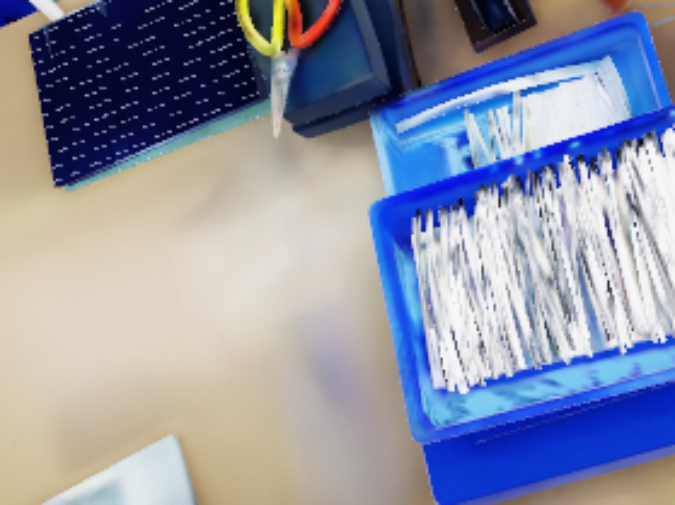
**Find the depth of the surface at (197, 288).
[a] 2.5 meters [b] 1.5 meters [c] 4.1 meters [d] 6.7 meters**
[b] 1.5 meters

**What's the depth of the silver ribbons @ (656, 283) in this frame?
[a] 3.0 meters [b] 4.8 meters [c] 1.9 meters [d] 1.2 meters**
[d] 1.2 meters

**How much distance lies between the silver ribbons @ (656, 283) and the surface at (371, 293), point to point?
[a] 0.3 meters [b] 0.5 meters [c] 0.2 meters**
[a] 0.3 meters

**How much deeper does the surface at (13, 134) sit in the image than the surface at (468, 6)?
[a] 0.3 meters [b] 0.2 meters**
[b] 0.2 meters

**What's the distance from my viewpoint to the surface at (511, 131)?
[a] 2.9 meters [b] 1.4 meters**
[b] 1.4 meters

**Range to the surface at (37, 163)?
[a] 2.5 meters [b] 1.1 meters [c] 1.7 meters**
[c] 1.7 meters

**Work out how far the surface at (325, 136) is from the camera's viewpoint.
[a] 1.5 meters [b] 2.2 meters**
[a] 1.5 meters

